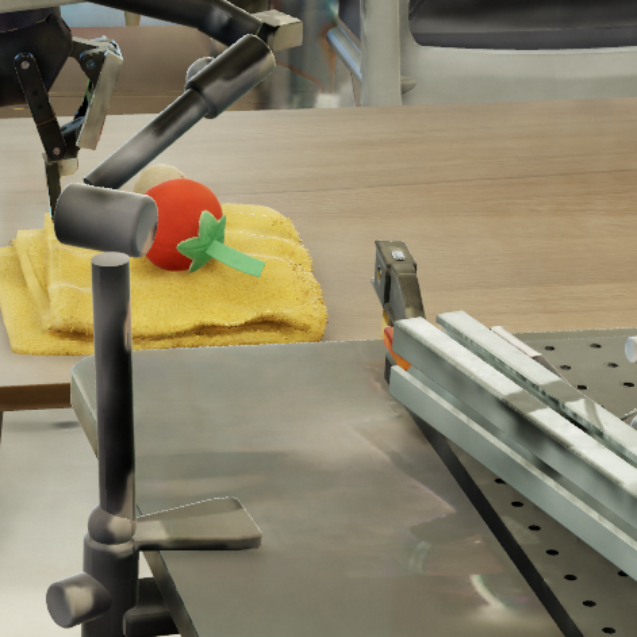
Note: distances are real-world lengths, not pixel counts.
spatial distance the spot at pixel column 237, row 249 to the spot at pixel column 230, row 486	0.43 m
estimated 3D distance, the spot at pixel column 419, row 311 to the red tomato toy at column 196, row 229	0.25 m
less depth (the spot at pixel column 230, row 486 vs the red tomato toy at column 196, row 229)	the spot at pixel column 230, row 486
depth at the spot at pixel column 419, row 311	1.65 m
viewer distance to the spot at pixel column 14, row 378	1.80 m
the spot at pixel column 237, row 249 or the spot at pixel column 396, row 359 in front	the spot at pixel column 396, row 359
straight-line distance the spot at pixel column 14, row 378 to the spot at pixel column 402, row 176	0.42 m
